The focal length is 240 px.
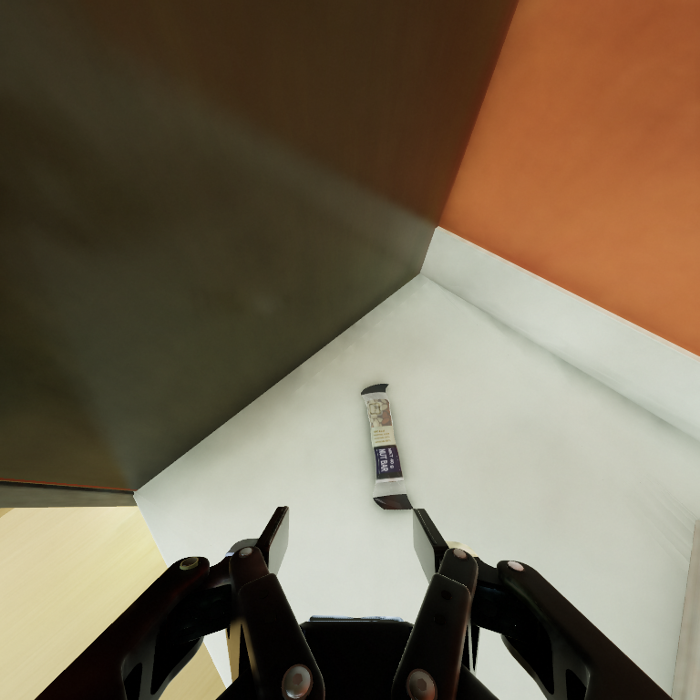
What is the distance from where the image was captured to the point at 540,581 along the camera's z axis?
0.09 metres

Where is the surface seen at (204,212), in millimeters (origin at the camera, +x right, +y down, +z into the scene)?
(-100, -95, 169)

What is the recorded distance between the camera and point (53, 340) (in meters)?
0.15

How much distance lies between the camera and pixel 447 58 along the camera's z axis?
238 mm

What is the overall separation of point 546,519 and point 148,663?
15.78 inches

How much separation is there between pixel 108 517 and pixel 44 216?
54.72 inches

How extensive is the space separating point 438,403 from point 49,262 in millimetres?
411

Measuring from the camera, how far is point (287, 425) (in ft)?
1.16

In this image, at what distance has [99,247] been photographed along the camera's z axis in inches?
5.57

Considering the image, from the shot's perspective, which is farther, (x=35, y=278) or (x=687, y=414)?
(x=687, y=414)

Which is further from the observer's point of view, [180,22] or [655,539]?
[655,539]

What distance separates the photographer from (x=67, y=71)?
0.10 meters

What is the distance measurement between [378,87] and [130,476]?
461 mm

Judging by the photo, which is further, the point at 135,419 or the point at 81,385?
the point at 135,419

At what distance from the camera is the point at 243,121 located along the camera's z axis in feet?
0.50

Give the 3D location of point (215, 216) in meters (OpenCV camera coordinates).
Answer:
(-0.096, -0.096, 0.175)

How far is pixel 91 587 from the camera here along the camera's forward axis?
34.15 inches
